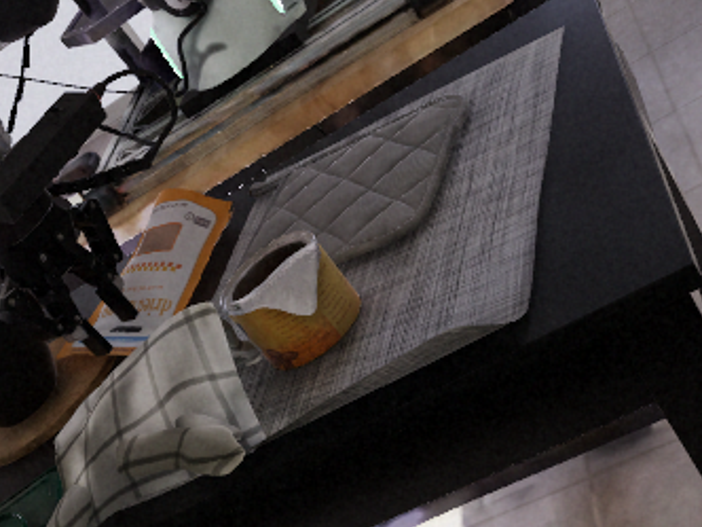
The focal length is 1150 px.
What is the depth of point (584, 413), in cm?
74.3
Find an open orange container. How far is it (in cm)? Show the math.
Location: (303, 333)
Endpoints: (249, 339), (334, 264)
Span in pixels = √((334 - 249)² + (339 - 264)²) = 113 px
Physical span ≈ 8.1 cm
Depth = focal length × physical span / span in pixels = 1150 × 8.1 / 113 = 82.4 cm
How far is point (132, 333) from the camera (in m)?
1.062
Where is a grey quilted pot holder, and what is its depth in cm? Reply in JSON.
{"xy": [375, 202], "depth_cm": 93.4}
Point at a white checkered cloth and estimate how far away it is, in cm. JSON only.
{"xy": [195, 420], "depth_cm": 78.1}
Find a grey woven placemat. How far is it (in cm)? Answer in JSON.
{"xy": [493, 155], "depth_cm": 89.2}
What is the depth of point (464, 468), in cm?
77.8
